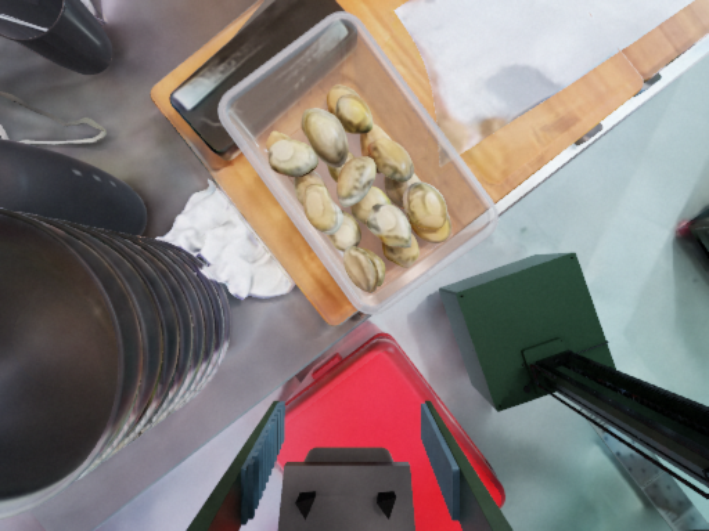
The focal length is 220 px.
From the viewpoint of this photo, the white cloth at column 208, row 217 is 30.0 cm away.
Along the camera's viewing axis, the wooden cutting board at column 562, row 118 is 27.5 cm out.
The shellfish at column 356, row 187 lies at roughly 23.5 cm from the camera.
Measured from the camera, the point at column 47, row 230 is 14.2 cm away.
The distance of the point at column 72, row 209 from the white cloth at column 208, row 217 is about 11.6 cm.
Along the camera's viewing axis, the point at column 171, row 321 is 18.4 cm out.
Looking through the camera, the point at column 481, row 176 is about 27.7 cm away.
The point at column 316, row 436 is at a depth of 67.1 cm.
